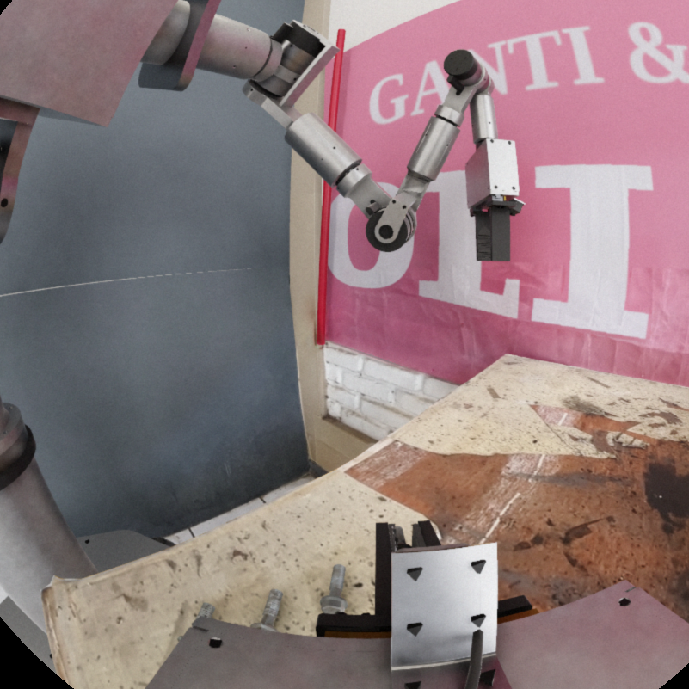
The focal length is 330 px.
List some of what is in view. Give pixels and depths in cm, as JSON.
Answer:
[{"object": "cover bolt", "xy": [326, 604], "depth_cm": 14.0}]

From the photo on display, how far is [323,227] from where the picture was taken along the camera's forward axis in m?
0.918

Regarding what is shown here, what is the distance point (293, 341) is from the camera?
3.855 feet

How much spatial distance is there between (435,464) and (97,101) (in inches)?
17.90

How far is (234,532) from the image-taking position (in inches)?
8.04

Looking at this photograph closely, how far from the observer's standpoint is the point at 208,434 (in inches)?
37.75

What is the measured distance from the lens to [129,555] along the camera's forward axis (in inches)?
18.36

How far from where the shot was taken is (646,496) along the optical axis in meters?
0.177

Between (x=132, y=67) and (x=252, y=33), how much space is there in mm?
203

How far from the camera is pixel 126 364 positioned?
2.468 feet

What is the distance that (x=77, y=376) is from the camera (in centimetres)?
65.1

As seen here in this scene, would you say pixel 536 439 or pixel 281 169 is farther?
pixel 281 169

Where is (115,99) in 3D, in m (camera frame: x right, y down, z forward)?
(-0.215, -0.213, 0.184)

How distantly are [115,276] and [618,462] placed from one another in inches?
42.15

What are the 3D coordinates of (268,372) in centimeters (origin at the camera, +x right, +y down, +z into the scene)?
(-26.2, 9.7, 111.0)

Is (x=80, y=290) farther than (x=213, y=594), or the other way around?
(x=80, y=290)

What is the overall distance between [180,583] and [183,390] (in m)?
0.826

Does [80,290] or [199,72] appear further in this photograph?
[199,72]
